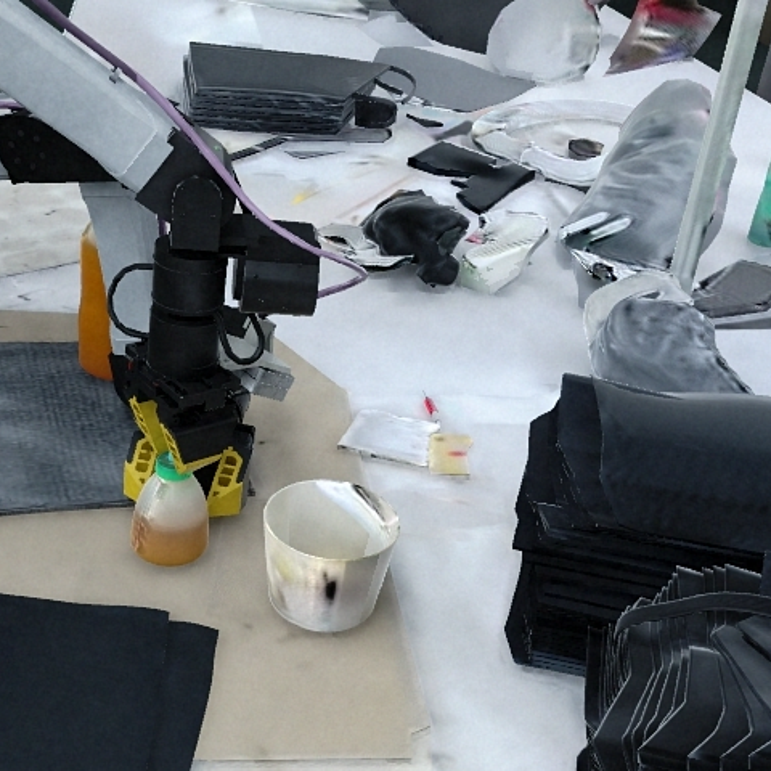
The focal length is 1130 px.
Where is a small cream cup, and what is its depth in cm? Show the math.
Position in the image: (338, 538)
Endpoints: (331, 480), (331, 632)
Span in the image = 632 − 480 = 152 px
Actual span ≈ 13.1 cm
Distance from the camera = focal length × actual span / span in the image = 1130 × 13.1 / 152 = 97.4 cm
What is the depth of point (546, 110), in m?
2.441
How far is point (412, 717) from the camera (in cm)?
86.4
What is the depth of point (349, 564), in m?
0.886
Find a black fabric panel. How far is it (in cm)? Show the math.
Position in the image: (180, 686)
Endpoints: (159, 694), (206, 702)
Span in the image = √((206 − 159)² + (702 − 694)²) = 48 px
Actual span ≈ 3.6 cm
Distance from the camera = focal length × actual span / span in the image = 1130 × 3.6 / 48 = 84.8 cm
